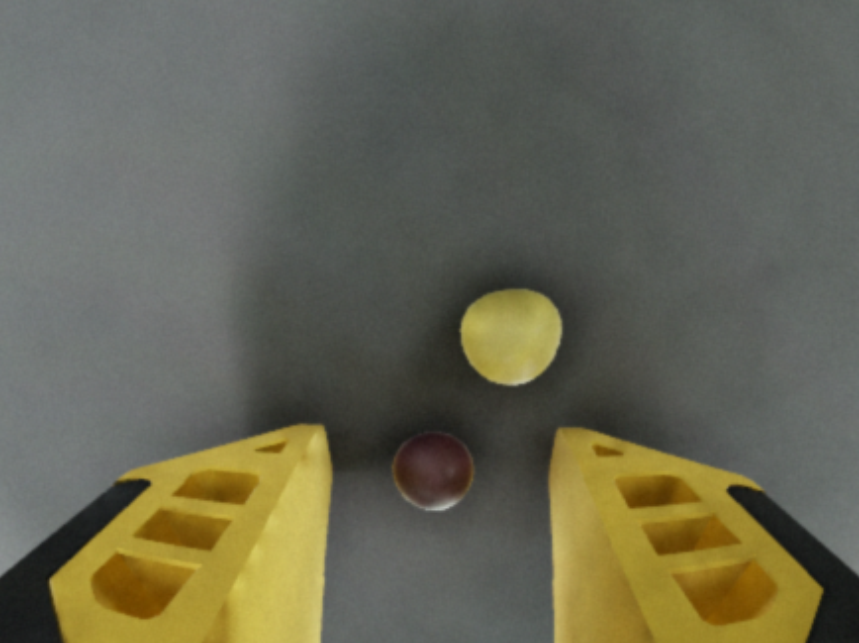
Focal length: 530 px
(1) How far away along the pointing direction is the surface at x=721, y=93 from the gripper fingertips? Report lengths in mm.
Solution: 10 mm
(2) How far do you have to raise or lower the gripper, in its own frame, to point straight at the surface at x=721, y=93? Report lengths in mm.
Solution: 63 mm up
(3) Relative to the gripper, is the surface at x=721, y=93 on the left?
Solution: no
